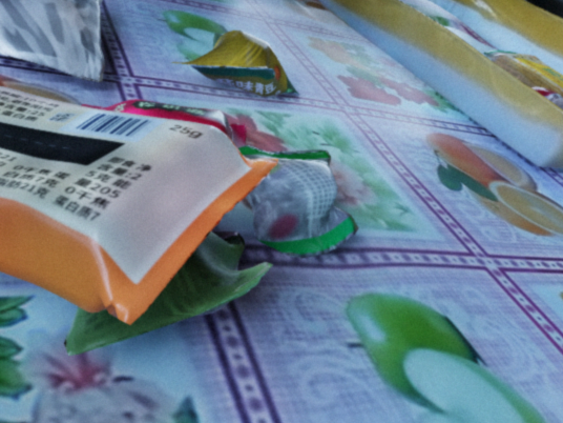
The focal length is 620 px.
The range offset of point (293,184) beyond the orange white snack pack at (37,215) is ten centimetres.
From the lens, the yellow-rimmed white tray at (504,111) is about thirty-eight centimetres away.
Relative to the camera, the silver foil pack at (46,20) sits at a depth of twenty-five centimetres.
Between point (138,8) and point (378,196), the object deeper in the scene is point (138,8).
